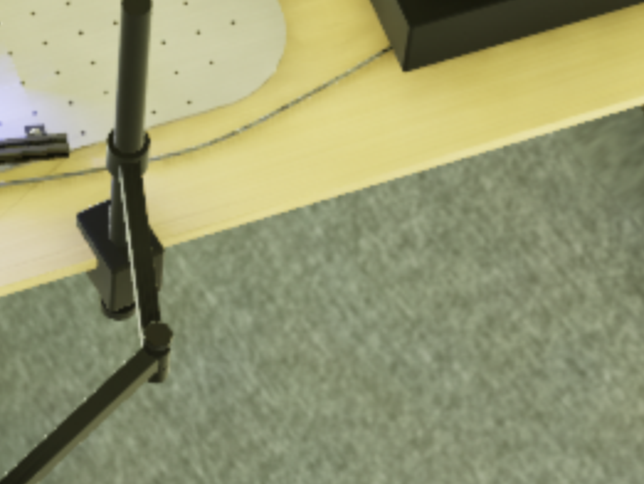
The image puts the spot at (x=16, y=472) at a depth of 13.1 ft.
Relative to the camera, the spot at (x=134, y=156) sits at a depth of 13.8 ft.
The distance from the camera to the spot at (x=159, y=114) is 14.6 ft.
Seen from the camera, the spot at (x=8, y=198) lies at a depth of 14.4 ft.
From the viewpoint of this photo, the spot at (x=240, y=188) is 14.5 ft away.
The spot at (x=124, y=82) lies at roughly 13.5 ft from the camera.
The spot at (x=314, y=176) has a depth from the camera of 14.6 ft.
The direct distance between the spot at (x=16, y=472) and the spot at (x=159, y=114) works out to 1.9 ft.
